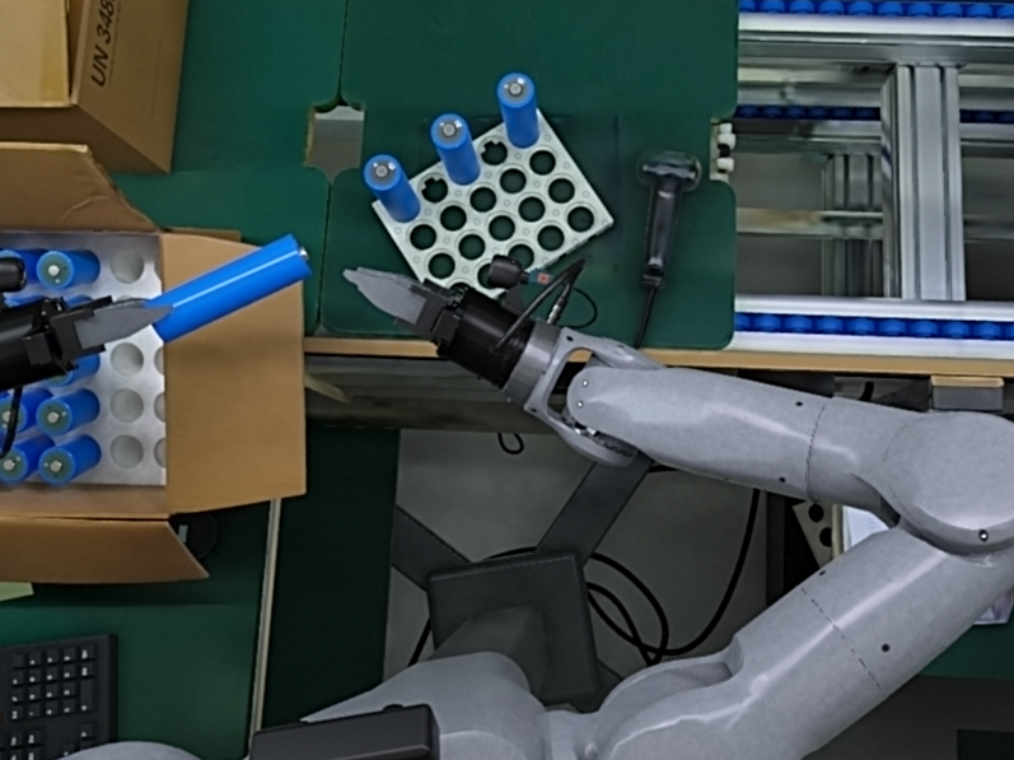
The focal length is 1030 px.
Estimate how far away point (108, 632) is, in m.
1.21
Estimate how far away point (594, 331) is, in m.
1.22
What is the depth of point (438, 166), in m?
1.24
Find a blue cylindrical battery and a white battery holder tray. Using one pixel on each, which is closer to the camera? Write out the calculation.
Blue cylindrical battery: at (251, 274), depth ≈ 87.3 cm
White battery holder tray: at (451, 247), depth ≈ 122.3 cm
Compare the depths: 87.3 < 122.3
Answer: blue cylindrical battery
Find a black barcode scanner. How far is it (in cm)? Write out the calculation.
Pixel: (677, 169)
Opposite edges: (649, 286), (672, 151)
Span in pixels = √((672 − 649)² + (286 − 151)²) = 137 px
Actual span ≈ 15.6 cm
Depth = focal length × actual span ÷ span in pixels = 1030 × 15.6 ÷ 137 = 117.3 cm
